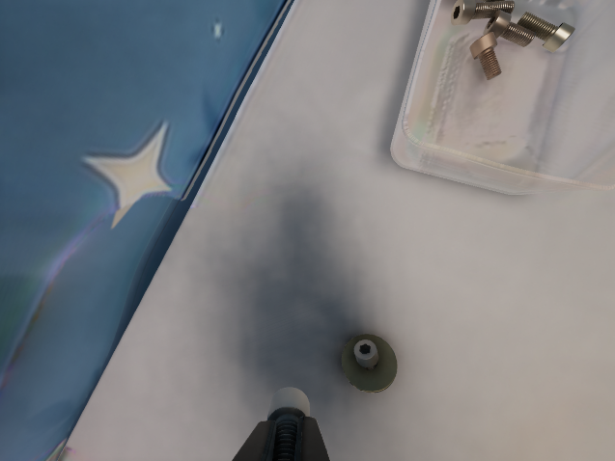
the point at (212, 136) camera distance = 183 millimetres
farther from camera (the point at (41, 338) vs the short bolt @ (521, 35)) = The short bolt @ (521, 35)
estimated depth of the washer @ (363, 383) = 142 millimetres
the short bolt @ (521, 35) to the point at (41, 338) dist = 316 millimetres
